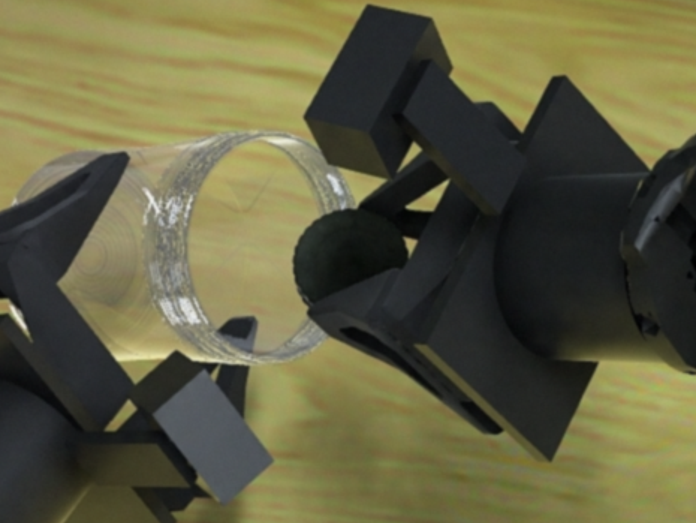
Prompt: Estimate the camera's range to pixel (425, 83).
A) 32 cm
B) 62 cm
Response: B)

Prompt: Is pixel (635, 283) farther from the camera than pixel (650, 412), or is it the other way around?
A) pixel (650, 412)
B) pixel (635, 283)
Response: A)

Prompt: What distance separates pixel (639, 83) from the camera?
A) 44 cm
B) 96 cm
Response: B)

